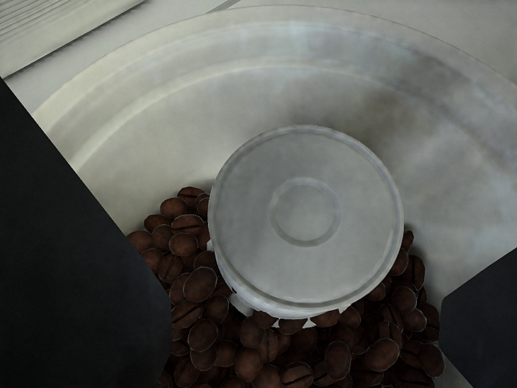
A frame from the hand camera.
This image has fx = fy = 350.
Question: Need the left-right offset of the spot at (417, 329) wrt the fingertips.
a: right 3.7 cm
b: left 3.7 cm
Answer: a

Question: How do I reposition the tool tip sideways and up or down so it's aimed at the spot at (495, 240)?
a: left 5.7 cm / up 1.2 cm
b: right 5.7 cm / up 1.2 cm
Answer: b

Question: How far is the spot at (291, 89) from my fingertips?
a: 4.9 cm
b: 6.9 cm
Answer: b

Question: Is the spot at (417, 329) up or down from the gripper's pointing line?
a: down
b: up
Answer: a

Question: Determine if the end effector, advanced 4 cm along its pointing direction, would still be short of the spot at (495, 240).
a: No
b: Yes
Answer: a

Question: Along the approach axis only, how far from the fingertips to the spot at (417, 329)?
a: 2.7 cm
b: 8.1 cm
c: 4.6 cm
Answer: a

